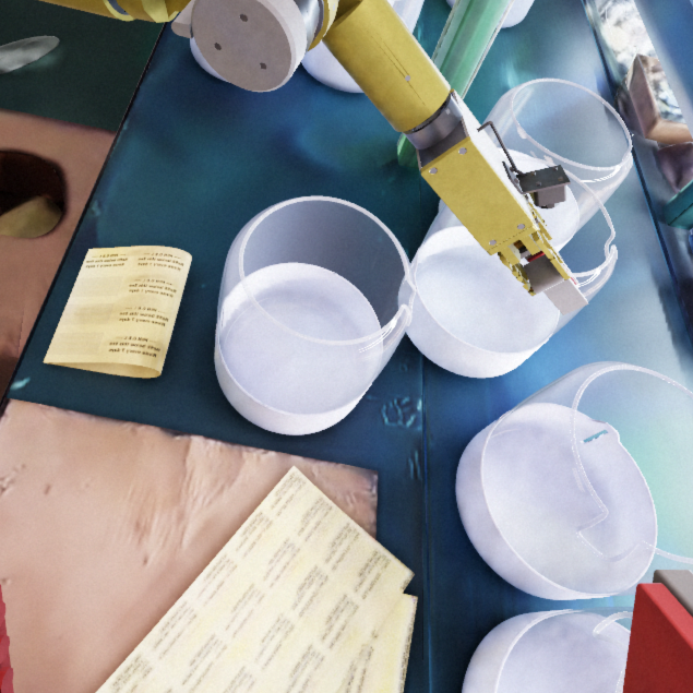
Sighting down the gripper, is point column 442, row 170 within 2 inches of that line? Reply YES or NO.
NO
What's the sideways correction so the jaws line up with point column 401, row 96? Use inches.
2.5 inches to the right or so.
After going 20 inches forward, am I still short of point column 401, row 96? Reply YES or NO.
NO
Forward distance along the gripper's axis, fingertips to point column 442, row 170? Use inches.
Around 12.2 inches to go.
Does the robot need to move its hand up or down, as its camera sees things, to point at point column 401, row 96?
It has to go up to point at point column 401, row 96.
